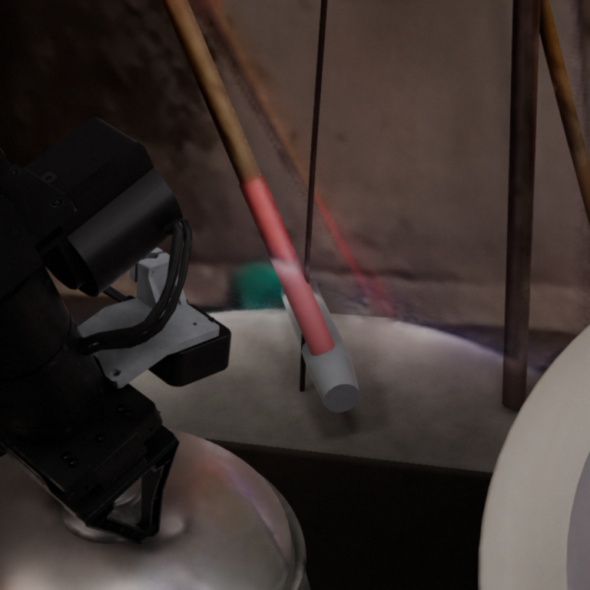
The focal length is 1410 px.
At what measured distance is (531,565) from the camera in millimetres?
822

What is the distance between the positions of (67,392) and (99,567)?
0.124 m

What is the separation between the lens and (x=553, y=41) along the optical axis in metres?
1.099

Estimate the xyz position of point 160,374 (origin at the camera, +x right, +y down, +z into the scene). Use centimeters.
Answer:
(-7.4, 4.4, 77.8)

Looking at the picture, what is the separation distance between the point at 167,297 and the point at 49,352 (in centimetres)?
6.4

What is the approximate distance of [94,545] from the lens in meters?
0.799

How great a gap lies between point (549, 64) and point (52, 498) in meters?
0.533

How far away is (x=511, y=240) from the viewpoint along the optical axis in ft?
3.867

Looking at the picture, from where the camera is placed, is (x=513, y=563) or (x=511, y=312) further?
(x=511, y=312)

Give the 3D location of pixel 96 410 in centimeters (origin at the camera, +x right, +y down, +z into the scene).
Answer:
(-10.4, 6.1, 74.0)

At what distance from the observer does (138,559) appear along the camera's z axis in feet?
2.604

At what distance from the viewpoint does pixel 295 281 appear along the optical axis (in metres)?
1.217

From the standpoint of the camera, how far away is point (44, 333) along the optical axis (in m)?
0.690

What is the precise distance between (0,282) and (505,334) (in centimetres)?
66.7

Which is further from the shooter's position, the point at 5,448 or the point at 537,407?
the point at 537,407

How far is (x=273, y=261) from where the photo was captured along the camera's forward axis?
47.94 inches

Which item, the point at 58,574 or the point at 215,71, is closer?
the point at 58,574
